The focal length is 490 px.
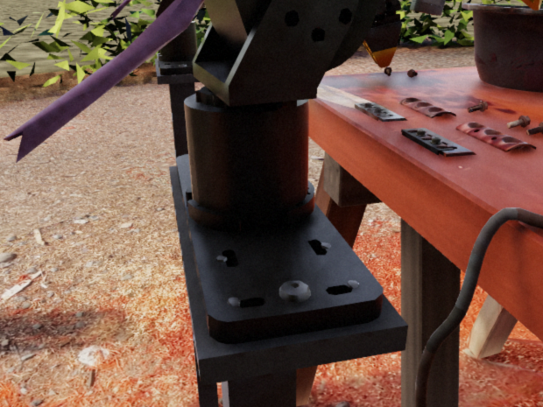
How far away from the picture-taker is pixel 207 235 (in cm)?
23.7

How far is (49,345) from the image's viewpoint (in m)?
1.362

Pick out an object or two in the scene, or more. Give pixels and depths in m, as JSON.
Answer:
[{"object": "round tub", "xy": [525, 33], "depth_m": 0.625}, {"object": "slotted metal plate", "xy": [425, 141], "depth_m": 0.449}, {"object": "grinder cord", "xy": [421, 378], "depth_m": 0.334}]

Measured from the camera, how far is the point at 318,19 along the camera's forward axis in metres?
0.201

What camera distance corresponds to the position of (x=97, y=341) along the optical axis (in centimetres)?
137.9

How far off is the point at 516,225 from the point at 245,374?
21.0 centimetres

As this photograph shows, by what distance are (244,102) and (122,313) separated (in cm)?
141.9

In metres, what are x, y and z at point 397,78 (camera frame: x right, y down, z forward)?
(0.194, -0.194, 0.773)

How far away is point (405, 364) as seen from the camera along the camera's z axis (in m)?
0.759

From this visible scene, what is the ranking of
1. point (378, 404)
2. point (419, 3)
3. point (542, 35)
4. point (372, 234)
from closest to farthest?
1. point (542, 35)
2. point (419, 3)
3. point (378, 404)
4. point (372, 234)

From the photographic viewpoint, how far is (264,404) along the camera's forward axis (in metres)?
0.302

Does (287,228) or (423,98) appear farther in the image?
(423,98)

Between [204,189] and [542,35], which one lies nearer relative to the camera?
[204,189]

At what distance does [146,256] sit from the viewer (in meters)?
1.818

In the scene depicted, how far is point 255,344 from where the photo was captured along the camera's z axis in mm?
179

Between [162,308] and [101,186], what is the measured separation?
3.843 ft

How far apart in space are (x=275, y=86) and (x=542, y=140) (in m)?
0.357

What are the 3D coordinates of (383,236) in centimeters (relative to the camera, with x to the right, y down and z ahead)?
(43.5, 13.0, 194.4)
